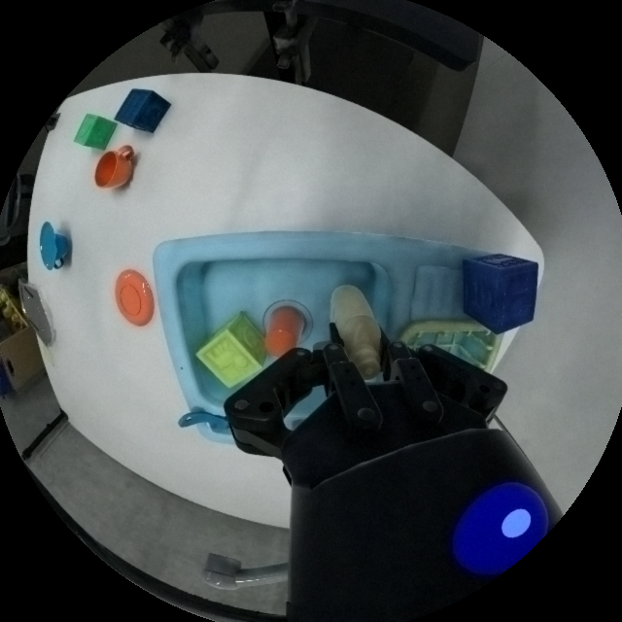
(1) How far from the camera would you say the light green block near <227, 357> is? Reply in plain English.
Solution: It's roughly 21.4 cm from the lens.
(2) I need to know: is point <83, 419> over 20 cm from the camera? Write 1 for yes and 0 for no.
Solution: 1
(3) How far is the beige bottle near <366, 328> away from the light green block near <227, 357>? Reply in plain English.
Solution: Straight line: 14.7 cm.
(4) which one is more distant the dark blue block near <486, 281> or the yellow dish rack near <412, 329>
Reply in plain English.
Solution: The yellow dish rack is the farther one.
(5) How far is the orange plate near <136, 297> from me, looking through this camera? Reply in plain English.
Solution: About 27.8 cm.
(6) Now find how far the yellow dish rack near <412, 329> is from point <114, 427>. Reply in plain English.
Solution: Just about 80.4 cm.
